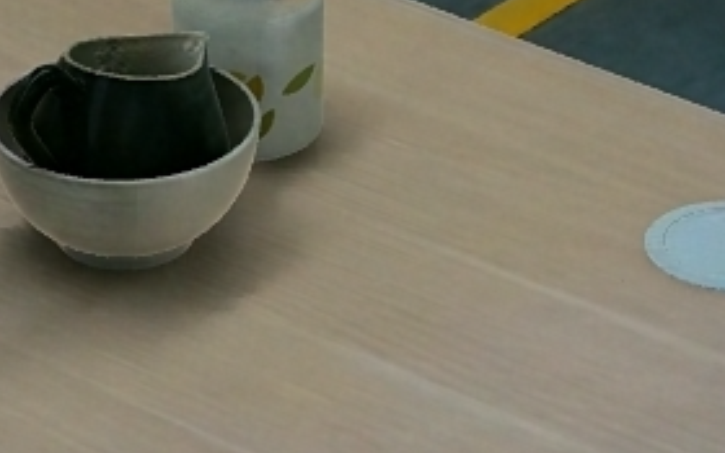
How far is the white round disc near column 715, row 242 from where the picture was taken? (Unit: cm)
about 202 cm
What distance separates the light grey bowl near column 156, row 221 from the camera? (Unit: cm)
about 196 cm
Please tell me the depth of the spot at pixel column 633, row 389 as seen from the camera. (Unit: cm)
about 192 cm
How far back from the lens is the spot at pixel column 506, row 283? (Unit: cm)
about 199 cm
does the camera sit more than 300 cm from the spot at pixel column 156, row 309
no
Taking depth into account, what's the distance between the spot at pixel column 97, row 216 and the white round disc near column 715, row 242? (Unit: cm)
about 27 cm
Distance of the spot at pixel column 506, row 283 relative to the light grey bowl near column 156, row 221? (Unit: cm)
about 15 cm
